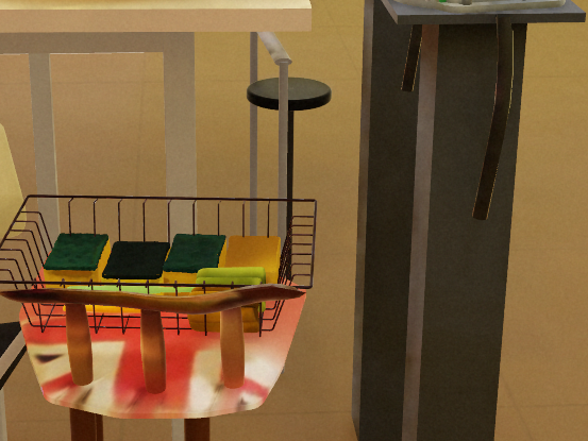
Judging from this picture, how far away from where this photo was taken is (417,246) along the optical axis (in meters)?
1.892

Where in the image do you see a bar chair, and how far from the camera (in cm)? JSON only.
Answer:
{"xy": [87, 360], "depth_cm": 140.9}

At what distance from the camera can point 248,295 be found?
1345 mm

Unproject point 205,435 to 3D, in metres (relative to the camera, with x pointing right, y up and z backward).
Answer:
(-0.109, -0.264, -1.648)

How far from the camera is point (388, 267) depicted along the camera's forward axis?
8.019 ft

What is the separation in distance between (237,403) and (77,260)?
33.1cm

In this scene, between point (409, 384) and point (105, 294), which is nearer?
point (105, 294)

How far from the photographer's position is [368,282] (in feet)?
8.044

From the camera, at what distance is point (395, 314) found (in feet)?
8.140

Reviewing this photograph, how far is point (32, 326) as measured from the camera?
1.561 m

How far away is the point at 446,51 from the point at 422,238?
276 mm

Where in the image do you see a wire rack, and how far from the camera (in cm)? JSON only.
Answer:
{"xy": [313, 248], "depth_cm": 156.7}

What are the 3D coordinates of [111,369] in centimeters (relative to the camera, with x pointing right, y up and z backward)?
(-20.0, -16.2, -146.0)

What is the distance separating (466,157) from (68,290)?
2.130 feet

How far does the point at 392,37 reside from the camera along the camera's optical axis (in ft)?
7.490

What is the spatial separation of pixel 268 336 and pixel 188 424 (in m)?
0.184

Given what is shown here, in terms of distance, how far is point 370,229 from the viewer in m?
2.412

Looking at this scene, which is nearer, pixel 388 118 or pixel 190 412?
pixel 190 412

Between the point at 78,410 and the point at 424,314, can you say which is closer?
the point at 78,410
